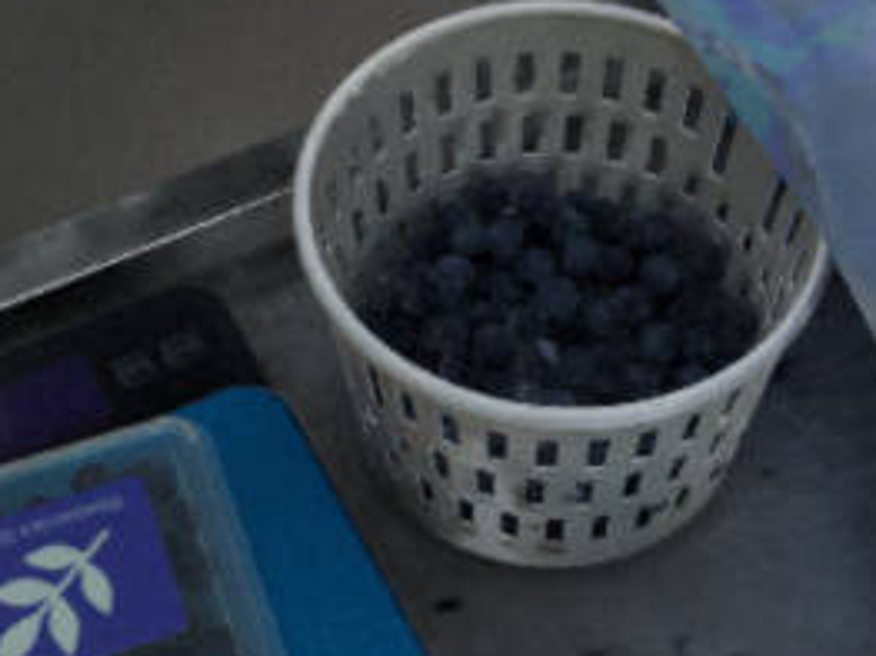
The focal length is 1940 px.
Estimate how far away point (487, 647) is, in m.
0.67
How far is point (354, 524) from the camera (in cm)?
65.4
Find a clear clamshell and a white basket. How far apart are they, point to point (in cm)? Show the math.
Clear clamshell: at (94, 557), depth ≈ 60.5 cm
White basket: at (644, 34), depth ≈ 69.2 cm
Offset in the image plane ≈ 24.9 cm
Depth offset = 69.2 - 60.5 = 8.7 cm
Distance = √(offset in the image plane² + depth offset²) = √(24.9² + 8.7²) = 26.4 cm
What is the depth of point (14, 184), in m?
1.91
